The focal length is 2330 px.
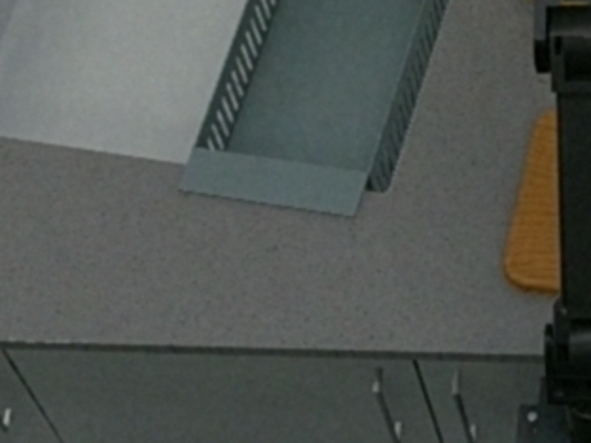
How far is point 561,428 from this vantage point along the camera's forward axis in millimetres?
2100

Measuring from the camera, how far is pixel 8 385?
2.592 m

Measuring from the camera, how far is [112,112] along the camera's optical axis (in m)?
2.798

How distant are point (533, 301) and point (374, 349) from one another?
0.542ft

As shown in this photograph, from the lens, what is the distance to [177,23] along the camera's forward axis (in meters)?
2.849

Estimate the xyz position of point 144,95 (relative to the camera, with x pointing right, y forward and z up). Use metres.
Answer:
(-0.181, 2.802, 0.152)

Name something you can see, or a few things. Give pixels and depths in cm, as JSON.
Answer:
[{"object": "gray-green slotted basket", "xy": [381, 36], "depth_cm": 265.0}]

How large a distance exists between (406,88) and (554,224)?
27.1 centimetres

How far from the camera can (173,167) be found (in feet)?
8.236

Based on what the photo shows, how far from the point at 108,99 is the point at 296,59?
275 mm

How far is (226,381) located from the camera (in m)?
2.510

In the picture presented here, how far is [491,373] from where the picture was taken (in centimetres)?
241.2

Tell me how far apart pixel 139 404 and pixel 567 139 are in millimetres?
790

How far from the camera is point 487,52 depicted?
250.7cm

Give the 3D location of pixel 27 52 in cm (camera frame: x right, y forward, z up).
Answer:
(-33.1, 287.3, 21.0)
